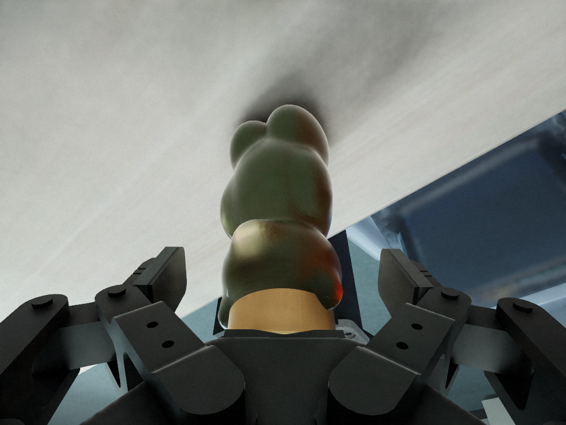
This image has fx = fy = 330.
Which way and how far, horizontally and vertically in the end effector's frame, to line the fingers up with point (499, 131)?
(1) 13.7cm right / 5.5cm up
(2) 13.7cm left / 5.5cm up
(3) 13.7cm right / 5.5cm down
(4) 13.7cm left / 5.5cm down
(1)
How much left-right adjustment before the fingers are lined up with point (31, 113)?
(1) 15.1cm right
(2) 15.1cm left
(2)
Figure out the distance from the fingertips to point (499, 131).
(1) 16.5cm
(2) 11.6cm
(1)
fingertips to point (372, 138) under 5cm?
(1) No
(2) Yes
(1)
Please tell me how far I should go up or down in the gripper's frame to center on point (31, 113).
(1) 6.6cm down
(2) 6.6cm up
(2)
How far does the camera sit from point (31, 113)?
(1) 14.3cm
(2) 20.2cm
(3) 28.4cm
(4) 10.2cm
(2)
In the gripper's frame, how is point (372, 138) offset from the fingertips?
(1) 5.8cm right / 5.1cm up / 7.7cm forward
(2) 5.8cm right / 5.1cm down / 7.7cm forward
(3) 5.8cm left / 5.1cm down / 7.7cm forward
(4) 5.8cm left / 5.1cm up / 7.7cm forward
(1)
